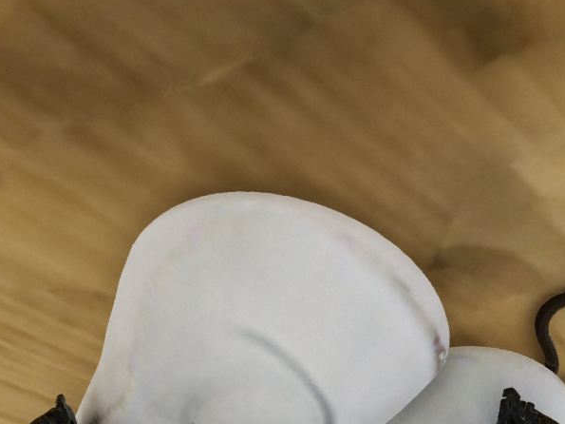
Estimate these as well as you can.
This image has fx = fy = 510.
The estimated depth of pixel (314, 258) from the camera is 84 mm.
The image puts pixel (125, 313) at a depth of 96 mm.
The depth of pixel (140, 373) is 90 mm.
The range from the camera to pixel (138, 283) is 95 mm.
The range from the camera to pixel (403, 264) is 88 mm.
